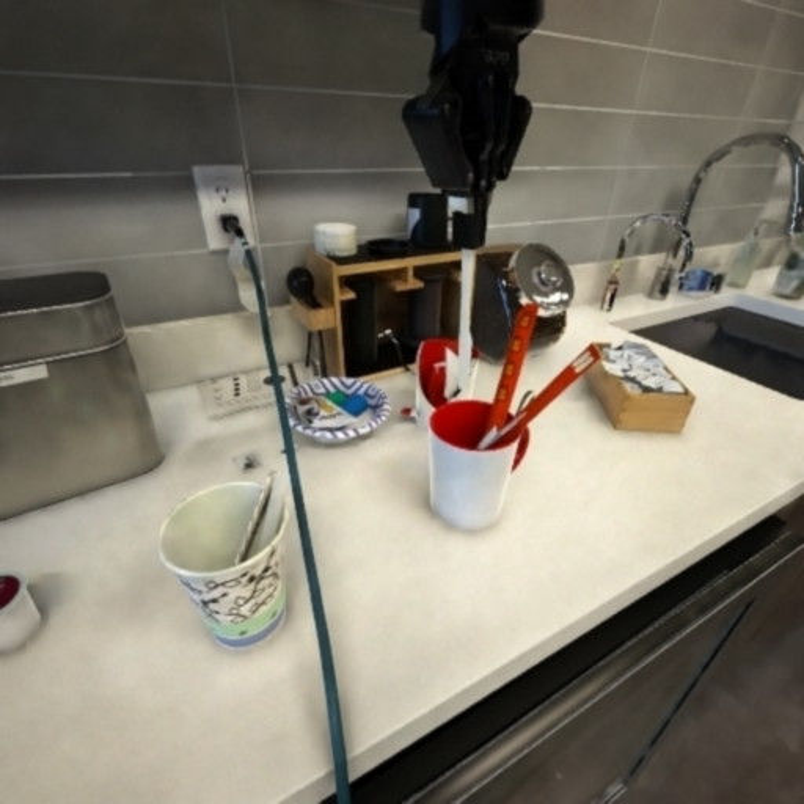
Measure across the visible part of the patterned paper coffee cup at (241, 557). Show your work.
True size ≈ 12.7 cm
Edges: (196, 493), (284, 618)
Size in pixels = √((284 - 196)² + (618 - 493)²) = 153 px
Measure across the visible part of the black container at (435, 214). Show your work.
True size ≈ 6.5 cm
Edges: (407, 221), (447, 221)
Size in pixels = 447 - 407 = 40 px
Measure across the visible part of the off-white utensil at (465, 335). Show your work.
True size ≈ 12.3 cm
Edges: (464, 387), (467, 249)
Size in pixels = √((467 - 464)² + (387 - 249)²) = 138 px
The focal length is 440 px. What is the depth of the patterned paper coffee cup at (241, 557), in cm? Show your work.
Distance = focal length × true size / size in pixels = 440 × 12.7 / 153 = 36.5 cm
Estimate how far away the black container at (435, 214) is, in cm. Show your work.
Distance = focal length × true size / size in pixels = 440 × 6.5 / 40 = 71.5 cm
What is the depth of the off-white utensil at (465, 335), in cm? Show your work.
Distance = focal length × true size / size in pixels = 440 × 12.3 / 138 = 39.2 cm
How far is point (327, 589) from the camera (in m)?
0.399
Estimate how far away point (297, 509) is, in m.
0.380
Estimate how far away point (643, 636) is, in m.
0.423
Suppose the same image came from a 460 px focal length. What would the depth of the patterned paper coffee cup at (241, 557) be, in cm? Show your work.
Distance = focal length × true size / size in pixels = 460 × 12.7 / 153 = 38.2 cm
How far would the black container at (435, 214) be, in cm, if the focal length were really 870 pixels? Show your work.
Distance = focal length × true size / size in pixels = 870 × 6.5 / 40 = 141.4 cm
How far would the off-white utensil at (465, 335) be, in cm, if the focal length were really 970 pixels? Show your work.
Distance = focal length × true size / size in pixels = 970 × 12.3 / 138 = 86.5 cm
